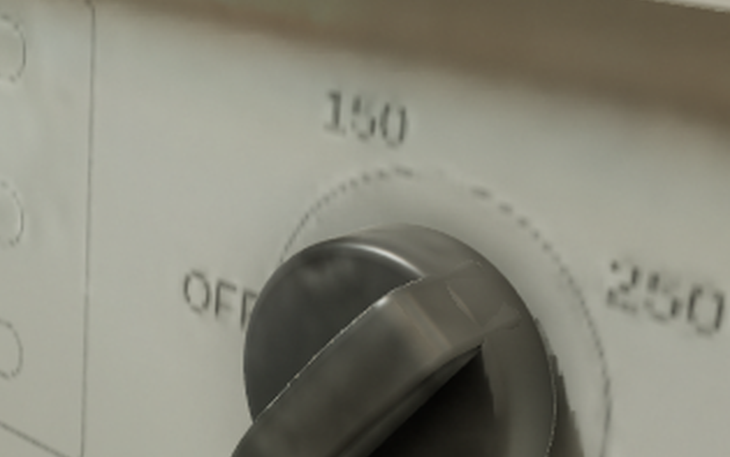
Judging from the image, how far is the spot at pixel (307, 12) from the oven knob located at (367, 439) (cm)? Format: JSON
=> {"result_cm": 5.6}
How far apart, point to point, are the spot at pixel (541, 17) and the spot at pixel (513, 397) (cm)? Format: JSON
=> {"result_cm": 4.3}
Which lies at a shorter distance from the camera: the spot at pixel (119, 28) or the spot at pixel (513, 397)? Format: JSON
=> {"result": "spot at pixel (513, 397)"}
